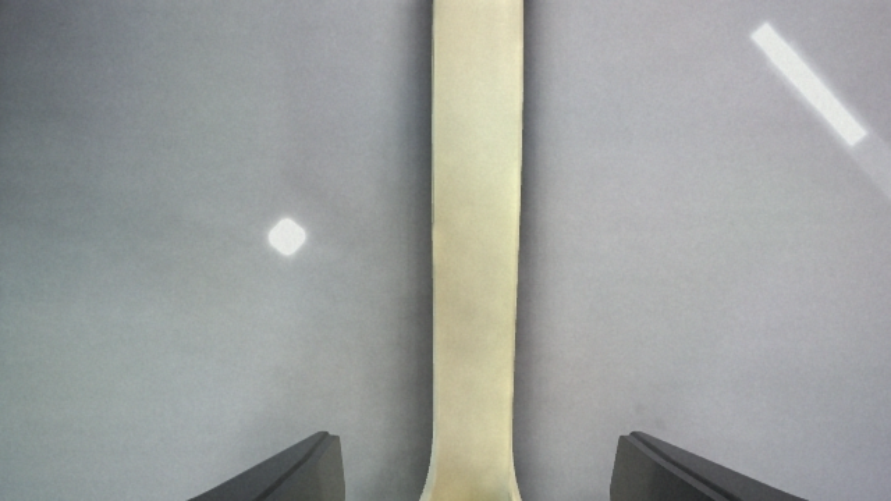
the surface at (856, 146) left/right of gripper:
right
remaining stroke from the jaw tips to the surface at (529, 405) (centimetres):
3
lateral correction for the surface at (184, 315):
left
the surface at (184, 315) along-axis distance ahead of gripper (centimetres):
3
